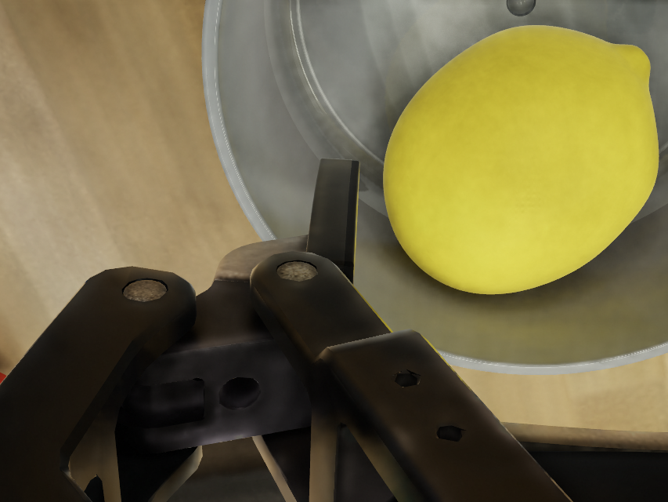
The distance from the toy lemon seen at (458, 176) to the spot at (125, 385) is 3.8 in.
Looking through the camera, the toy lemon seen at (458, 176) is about 7.2 in away.
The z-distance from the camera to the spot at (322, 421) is 4.0 in.
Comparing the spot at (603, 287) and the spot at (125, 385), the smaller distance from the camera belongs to the spot at (125, 385).
